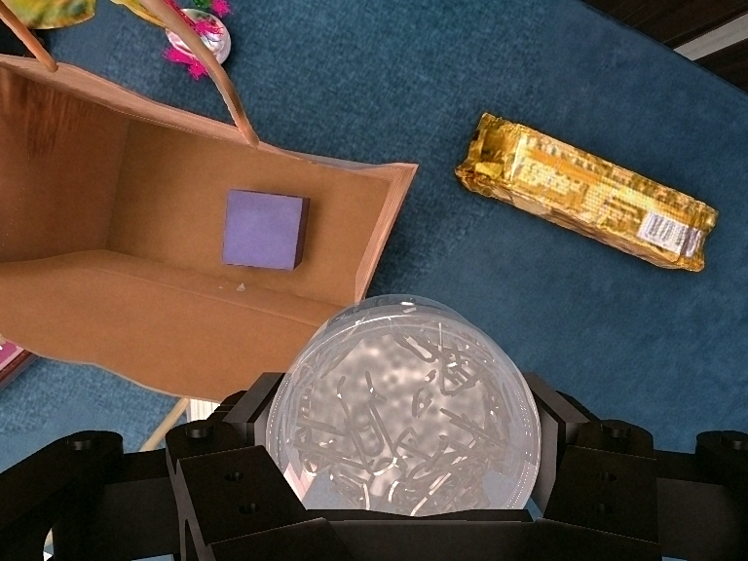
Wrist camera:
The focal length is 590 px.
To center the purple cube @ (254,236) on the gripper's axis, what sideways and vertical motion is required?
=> 0.088 m to the left, 0.028 m up
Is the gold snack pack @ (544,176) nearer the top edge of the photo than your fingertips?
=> yes
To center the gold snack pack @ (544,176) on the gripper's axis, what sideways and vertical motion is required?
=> 0.114 m to the right, 0.069 m up
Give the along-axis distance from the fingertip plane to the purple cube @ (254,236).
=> 0.265 m
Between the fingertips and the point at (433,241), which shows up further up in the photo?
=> the point at (433,241)
